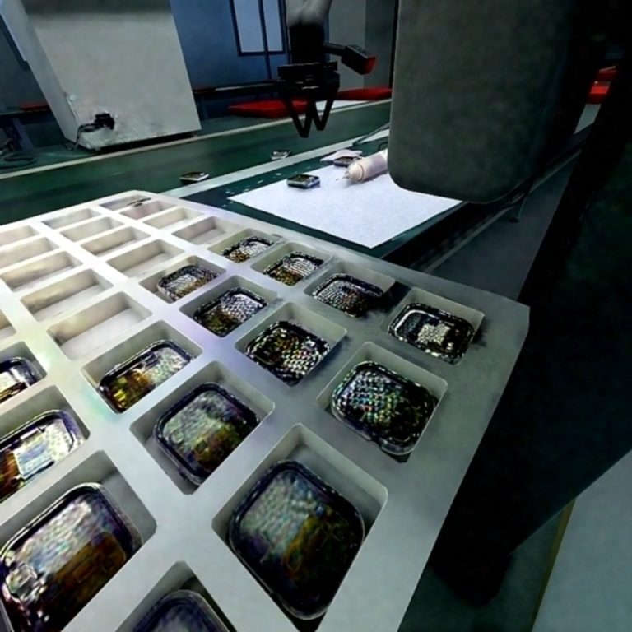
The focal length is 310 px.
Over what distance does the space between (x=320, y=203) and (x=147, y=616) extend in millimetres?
400

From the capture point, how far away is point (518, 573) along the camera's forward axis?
525mm

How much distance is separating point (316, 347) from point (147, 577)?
0.401 feet

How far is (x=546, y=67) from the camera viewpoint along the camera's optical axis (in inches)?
6.05

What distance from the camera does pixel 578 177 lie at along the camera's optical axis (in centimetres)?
18.9

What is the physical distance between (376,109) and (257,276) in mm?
1256

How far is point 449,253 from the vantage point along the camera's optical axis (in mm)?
1433

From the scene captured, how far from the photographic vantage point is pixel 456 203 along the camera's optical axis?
382mm

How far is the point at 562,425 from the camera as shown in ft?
0.882

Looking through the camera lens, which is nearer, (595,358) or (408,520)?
(408,520)

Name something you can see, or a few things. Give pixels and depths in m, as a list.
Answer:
- small dark-rimmed container (309, 548): 0.114 m

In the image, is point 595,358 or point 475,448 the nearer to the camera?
point 475,448

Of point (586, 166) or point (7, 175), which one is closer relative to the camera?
point (586, 166)

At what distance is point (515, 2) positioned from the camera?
143 mm

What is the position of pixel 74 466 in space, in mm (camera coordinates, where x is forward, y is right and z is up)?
(130, -102, -63)

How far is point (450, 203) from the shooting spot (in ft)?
1.256

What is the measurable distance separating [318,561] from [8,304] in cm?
26.8

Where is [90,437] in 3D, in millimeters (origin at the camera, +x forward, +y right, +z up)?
(140, -102, -55)
